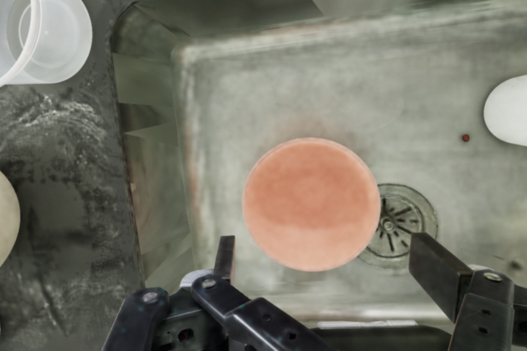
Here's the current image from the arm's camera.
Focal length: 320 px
What's the left-right and up-down distance between where the gripper is pointing and pixel (x=483, y=137)?
Options: right by 239 millimetres, up by 25 millimetres | left by 239 millimetres, up by 25 millimetres | right by 239 millimetres, down by 25 millimetres | left by 239 millimetres, down by 25 millimetres

right by 239 millimetres, up by 25 millimetres

What's the left-right and up-down distance between where the gripper is pointing and pixel (x=418, y=297)?
Options: left by 177 millimetres, up by 182 millimetres | right by 177 millimetres, up by 182 millimetres | left by 177 millimetres, down by 182 millimetres | right by 177 millimetres, down by 182 millimetres

right by 177 millimetres, down by 182 millimetres

Find the depth of the bowl at (x=297, y=188).
Options: 417 millimetres | 211 millimetres | 297 millimetres | 151 millimetres

417 millimetres

